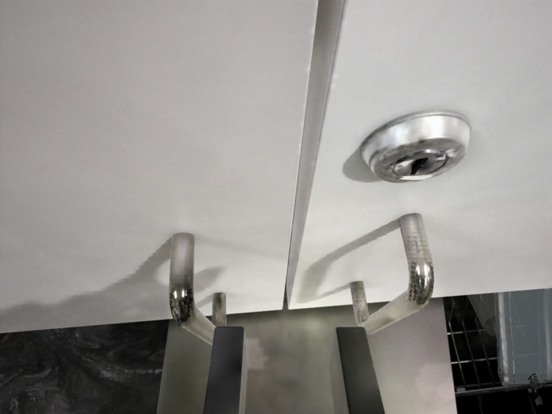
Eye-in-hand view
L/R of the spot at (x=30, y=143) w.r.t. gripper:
Left
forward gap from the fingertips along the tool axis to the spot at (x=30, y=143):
0.9 cm
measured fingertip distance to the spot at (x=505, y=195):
8.4 cm
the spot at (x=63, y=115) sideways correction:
Left: 4.3 cm
